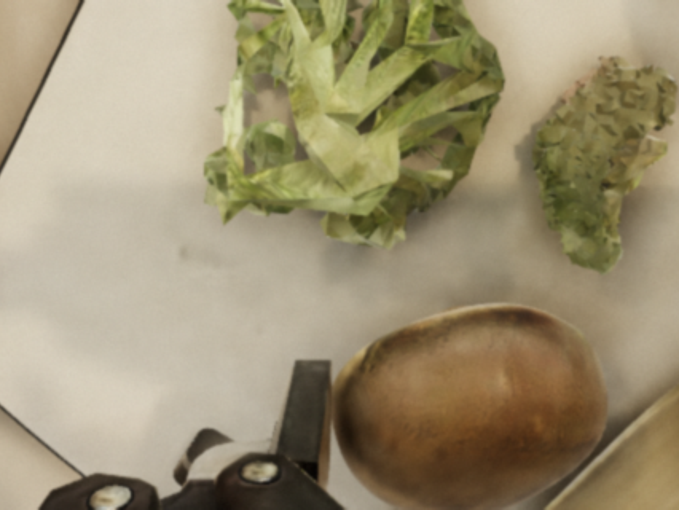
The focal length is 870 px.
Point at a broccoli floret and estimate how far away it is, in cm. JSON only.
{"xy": [345, 98], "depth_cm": 14.5}
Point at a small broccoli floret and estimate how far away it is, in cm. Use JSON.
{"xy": [565, 163], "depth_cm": 15.4}
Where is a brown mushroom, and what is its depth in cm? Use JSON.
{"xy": [486, 402], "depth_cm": 14.8}
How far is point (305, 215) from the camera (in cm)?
18.7
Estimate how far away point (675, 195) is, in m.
0.18
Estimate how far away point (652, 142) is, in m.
0.17
